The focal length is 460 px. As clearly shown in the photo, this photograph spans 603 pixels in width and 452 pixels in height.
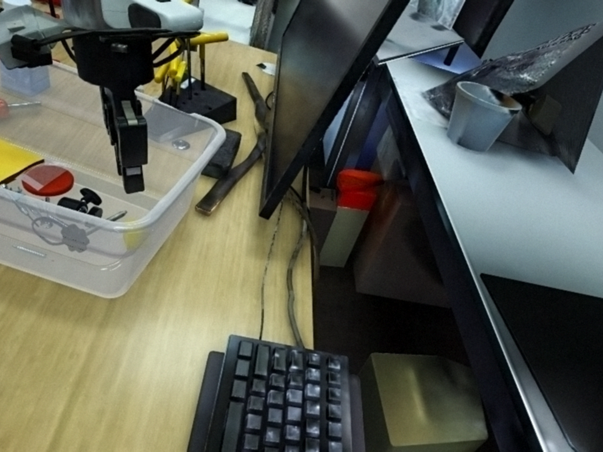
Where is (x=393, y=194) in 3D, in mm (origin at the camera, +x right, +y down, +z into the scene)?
(329, -113, 1610)

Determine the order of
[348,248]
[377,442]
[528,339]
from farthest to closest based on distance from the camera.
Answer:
[348,248] > [377,442] > [528,339]

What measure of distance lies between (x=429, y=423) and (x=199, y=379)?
452 millimetres

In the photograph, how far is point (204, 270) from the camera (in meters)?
0.619

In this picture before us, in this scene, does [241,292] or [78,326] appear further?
[241,292]

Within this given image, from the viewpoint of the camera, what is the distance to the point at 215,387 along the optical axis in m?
0.476

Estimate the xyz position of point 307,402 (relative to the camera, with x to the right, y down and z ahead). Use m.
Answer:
(0.006, 0.177, 0.457)

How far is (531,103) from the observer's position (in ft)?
3.976

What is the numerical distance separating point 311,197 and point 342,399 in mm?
1231

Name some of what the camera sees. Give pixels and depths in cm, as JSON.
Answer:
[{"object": "black monitor", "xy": [324, 35], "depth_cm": 69.5}, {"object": "flat red lid", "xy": [60, 185], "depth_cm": 64.9}]

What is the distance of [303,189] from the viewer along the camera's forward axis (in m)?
0.787

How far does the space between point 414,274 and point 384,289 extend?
0.135m

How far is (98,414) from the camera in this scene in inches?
17.54

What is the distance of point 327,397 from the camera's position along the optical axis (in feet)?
1.545

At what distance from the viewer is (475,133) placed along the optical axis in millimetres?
1140

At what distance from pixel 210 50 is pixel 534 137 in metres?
0.947

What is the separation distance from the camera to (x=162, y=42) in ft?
3.763

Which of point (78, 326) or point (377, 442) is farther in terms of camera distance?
point (377, 442)
